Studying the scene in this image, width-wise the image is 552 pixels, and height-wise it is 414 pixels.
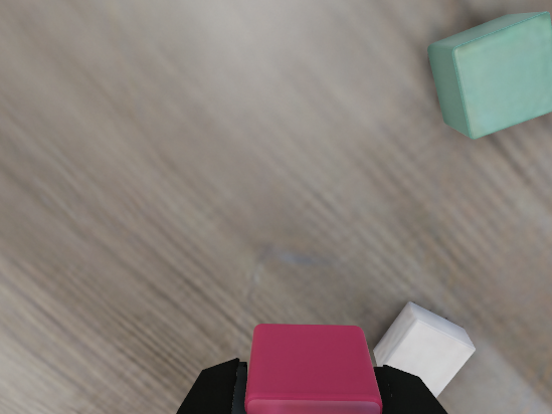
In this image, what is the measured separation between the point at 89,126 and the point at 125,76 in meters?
0.024

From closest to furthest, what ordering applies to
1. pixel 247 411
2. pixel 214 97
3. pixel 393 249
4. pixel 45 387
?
pixel 247 411, pixel 214 97, pixel 393 249, pixel 45 387

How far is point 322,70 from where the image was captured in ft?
0.594

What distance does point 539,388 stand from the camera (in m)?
0.229

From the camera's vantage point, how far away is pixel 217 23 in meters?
0.176

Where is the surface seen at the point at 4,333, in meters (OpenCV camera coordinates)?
(-0.120, 0.056, 0.223)

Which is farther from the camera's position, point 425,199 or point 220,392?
point 425,199

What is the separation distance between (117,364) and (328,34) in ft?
0.554

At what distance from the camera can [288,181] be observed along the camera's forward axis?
0.196m

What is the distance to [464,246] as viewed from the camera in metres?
0.204

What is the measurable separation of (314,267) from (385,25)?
3.86 inches

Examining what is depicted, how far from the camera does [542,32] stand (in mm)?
146

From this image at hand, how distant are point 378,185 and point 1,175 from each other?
148 millimetres

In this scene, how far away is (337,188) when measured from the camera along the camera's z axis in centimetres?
19.6

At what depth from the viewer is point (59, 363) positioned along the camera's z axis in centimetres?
22.8

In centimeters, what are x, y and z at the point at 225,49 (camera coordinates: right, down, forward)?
(-1.8, -5.6, 17.9)

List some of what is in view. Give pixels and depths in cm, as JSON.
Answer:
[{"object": "red cube block", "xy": [337, 404], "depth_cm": 10.3}, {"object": "green cube block", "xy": [492, 82], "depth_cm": 15.2}]

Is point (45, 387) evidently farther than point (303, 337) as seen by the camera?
Yes
